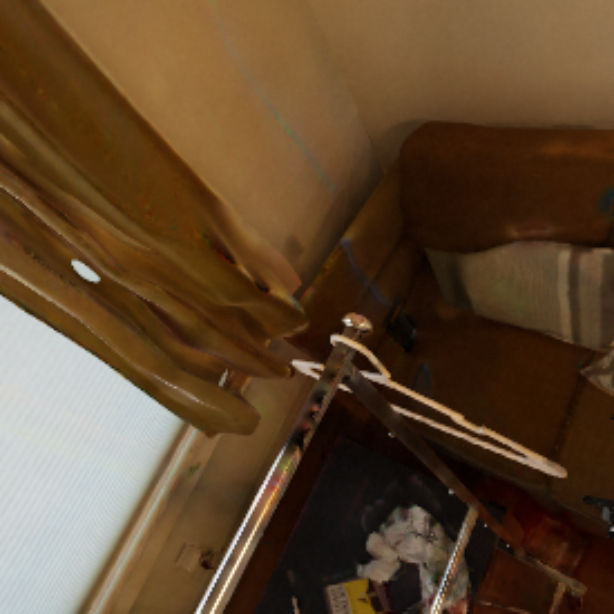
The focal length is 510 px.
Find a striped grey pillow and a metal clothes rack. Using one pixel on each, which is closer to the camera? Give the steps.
Striped grey pillow: pixel (568, 298), depth ≈ 146.7 cm
Metal clothes rack: pixel (253, 521), depth ≈ 50.6 cm
Depths: 50.6 < 146.7
Answer: metal clothes rack
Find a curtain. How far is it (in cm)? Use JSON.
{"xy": [14, 144], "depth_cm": 97.2}
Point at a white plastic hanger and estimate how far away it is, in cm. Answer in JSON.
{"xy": [559, 472], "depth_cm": 56.9}
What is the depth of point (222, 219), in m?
1.483
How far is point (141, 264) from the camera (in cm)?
130.6
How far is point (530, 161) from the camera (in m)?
1.496
